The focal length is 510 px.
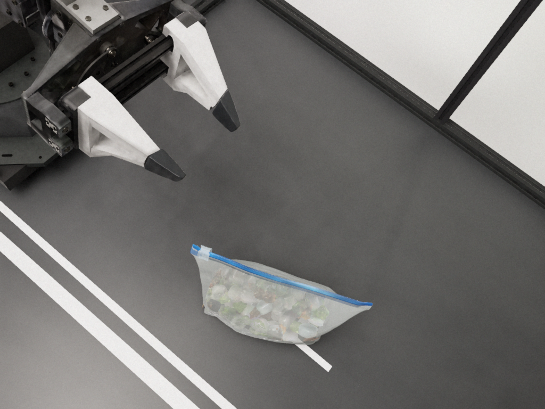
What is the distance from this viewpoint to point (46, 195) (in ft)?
2.273

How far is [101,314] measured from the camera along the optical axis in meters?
0.639

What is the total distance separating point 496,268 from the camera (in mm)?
739

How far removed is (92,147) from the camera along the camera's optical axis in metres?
0.385

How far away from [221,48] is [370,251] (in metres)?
0.404

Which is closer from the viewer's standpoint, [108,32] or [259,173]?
[108,32]

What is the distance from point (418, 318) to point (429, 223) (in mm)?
144

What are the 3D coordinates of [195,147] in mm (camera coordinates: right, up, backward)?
(-113, 84, -754)

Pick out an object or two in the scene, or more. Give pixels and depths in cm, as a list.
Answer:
- clear resealable bag (285,307): 57.3 cm

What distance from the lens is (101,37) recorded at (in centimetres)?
36.4

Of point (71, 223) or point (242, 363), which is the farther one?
point (71, 223)

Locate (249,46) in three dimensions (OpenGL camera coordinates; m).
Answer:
(-0.038, 0.259, -0.844)

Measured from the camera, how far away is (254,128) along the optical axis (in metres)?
0.781

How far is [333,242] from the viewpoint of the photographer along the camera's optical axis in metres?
0.722

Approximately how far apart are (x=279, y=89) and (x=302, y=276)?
306 mm

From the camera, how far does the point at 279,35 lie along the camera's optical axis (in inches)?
33.95

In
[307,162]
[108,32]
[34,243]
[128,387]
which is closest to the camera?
[108,32]

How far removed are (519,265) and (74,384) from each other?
0.621 metres
